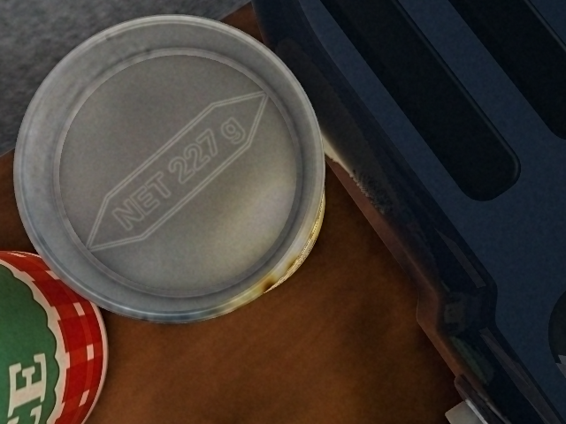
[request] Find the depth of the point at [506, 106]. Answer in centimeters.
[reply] About 12 cm
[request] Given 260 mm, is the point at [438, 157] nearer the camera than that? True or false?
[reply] True
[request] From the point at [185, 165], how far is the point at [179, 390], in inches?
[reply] About 3 in
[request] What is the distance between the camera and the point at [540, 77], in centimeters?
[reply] About 12 cm
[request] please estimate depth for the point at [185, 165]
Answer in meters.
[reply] About 0.12 m
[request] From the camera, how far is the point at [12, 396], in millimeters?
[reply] About 113 mm
